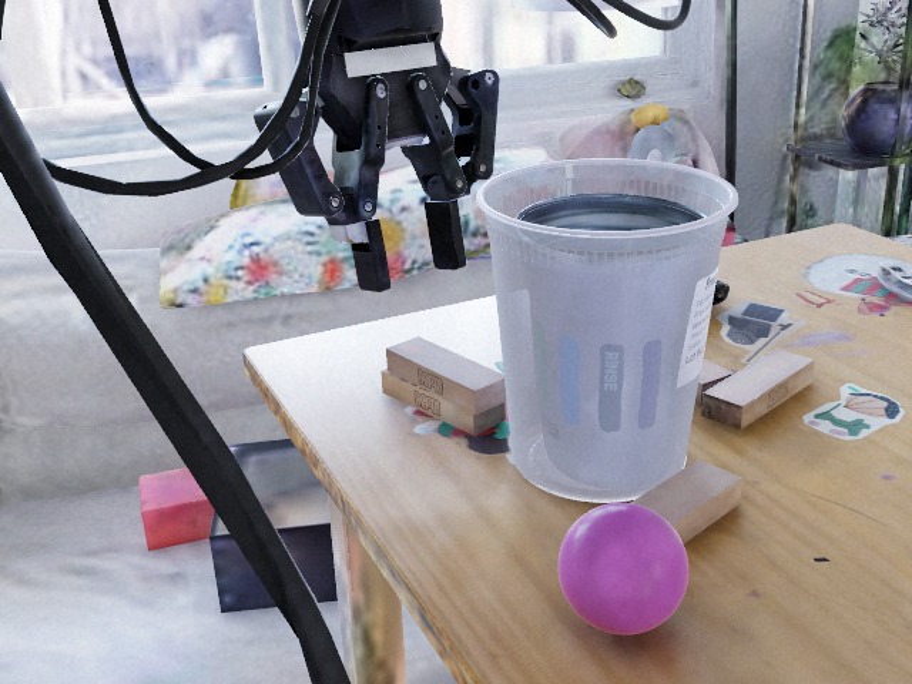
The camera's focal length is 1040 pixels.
how wide the pink toy ball is?

4.8 cm wide.

Between the pink toy ball and the wooden block at (448, 378), which is further from where the shot was taken?

The wooden block sits farther back.

Which of the white translucent plastic tub and the potted plant at (859, 116) is at the greater distance from the camera?

I'd go with the potted plant.

Find the real distance, not the image one, between the pink toy ball at (602, 570) and the wooden block at (448, 378).

Just about 19.2 cm.

